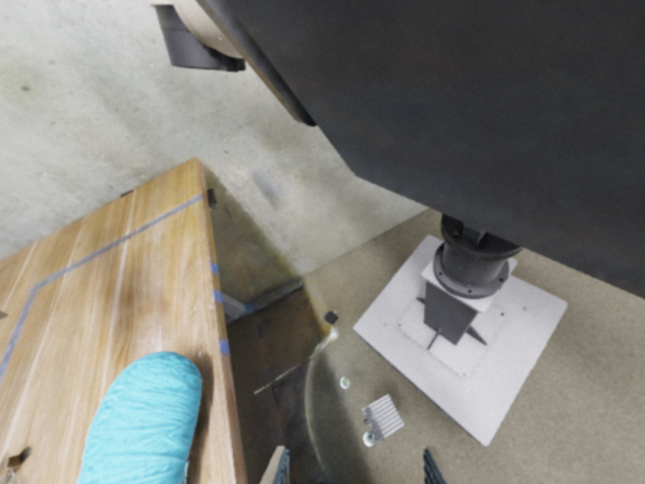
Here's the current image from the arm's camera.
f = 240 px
Prompt: Could you estimate how far the blue yarn at (140, 457) is from the fingertips of the gripper?
Response: approx. 25.2 cm

Prompt: Could you estimate how far the spot at pixel (232, 426) is from the fingertips of the gripper?
Response: approx. 26.2 cm

Prompt: Could you estimate how far the spot at pixel (548, 251) is from the fingertips of the gripper?
Response: approx. 20.6 cm

